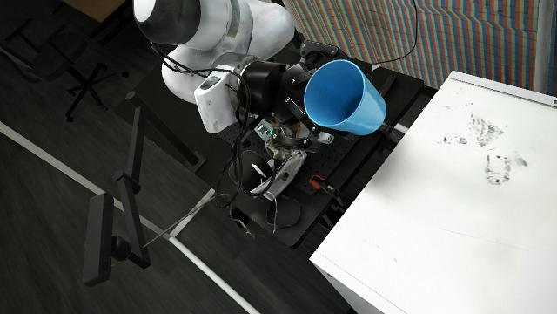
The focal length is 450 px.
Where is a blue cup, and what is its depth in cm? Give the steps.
Location: (340, 81)
Endpoints: (314, 73), (373, 132)
Apparent size = sqrt((373 - 314)**2 + (132 - 73)**2) = 83 px
Physical size ~ 10.0 cm
Depth = focal length * physical size / apparent size = 450 * 10.0 / 83 = 54.2 cm
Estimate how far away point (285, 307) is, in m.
2.033
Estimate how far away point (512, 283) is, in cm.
42.5
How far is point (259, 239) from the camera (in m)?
2.303
